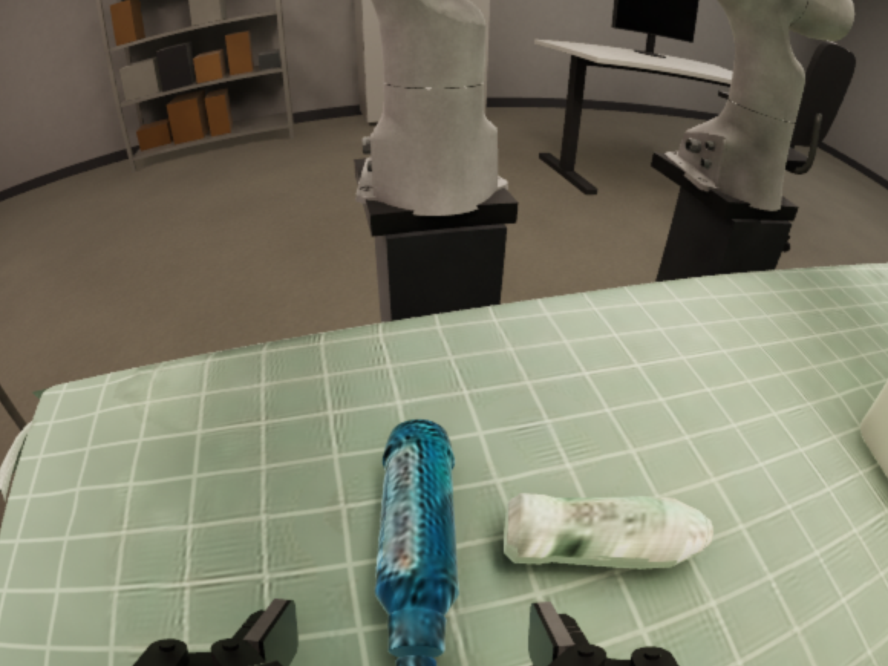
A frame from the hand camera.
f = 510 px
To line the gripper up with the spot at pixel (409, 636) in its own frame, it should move 3 mm to the left and 22 mm down.
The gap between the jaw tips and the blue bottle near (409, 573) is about 46 mm.
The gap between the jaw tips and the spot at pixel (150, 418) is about 275 mm.
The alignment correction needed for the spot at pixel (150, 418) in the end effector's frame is 207 mm to the left and 64 mm up.
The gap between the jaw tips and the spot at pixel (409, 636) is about 38 mm.
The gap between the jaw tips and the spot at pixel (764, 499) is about 261 mm.
